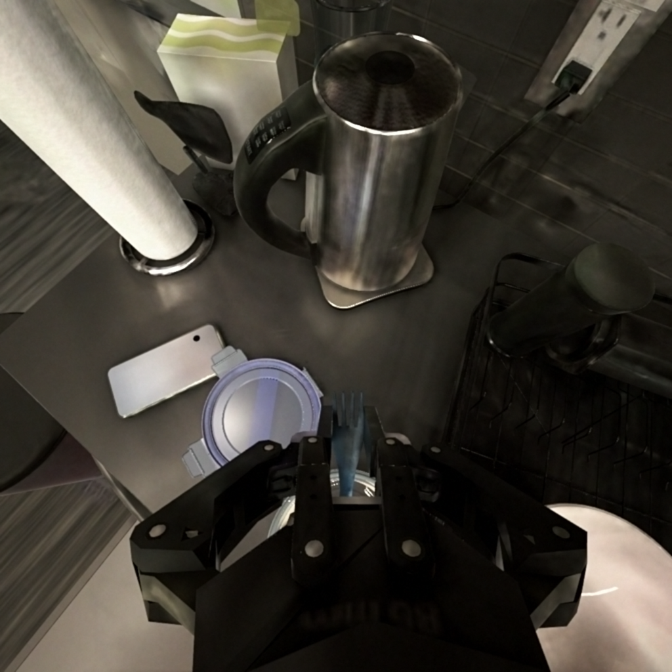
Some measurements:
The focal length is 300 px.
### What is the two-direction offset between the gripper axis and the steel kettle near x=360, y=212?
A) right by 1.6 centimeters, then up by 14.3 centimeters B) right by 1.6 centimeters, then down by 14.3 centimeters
A) right by 1.6 centimeters, then up by 14.3 centimeters

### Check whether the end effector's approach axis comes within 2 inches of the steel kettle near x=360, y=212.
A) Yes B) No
B) No

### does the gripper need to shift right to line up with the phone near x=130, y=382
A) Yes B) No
B) No

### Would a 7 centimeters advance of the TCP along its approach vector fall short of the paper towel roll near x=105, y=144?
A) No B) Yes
B) Yes

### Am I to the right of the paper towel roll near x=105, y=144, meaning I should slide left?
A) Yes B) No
A) Yes

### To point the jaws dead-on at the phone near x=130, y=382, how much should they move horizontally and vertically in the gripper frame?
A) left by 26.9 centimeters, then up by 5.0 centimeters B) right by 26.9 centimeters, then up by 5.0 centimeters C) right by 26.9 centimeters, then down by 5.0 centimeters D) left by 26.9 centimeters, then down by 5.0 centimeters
D) left by 26.9 centimeters, then down by 5.0 centimeters

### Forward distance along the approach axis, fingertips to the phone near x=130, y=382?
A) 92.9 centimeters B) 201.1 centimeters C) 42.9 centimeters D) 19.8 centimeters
D) 19.8 centimeters

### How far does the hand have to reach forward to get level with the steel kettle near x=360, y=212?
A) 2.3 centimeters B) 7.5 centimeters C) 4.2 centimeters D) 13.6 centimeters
D) 13.6 centimeters

